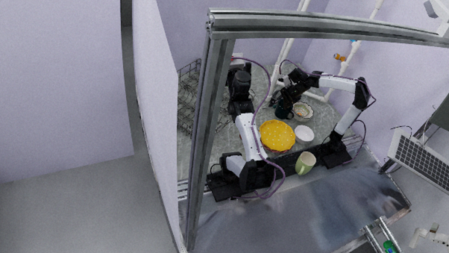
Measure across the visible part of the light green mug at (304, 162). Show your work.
Physical size: about 11.4 cm
Edge pixels: (296, 171), (312, 154)
Size in the image = sqrt((312 - 296)^2 + (171 - 154)^2) = 23 px
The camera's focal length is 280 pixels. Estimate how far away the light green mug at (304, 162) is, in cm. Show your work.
Distance from the camera = focal length * physical size / size in the image = 280 * 11.4 / 23 = 138.8 cm
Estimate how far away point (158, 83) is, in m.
0.54
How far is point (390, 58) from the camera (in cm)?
139.5
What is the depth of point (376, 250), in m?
1.14
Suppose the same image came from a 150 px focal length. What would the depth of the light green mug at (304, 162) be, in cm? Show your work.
Distance from the camera = focal length * physical size / size in the image = 150 * 11.4 / 23 = 74.3 cm
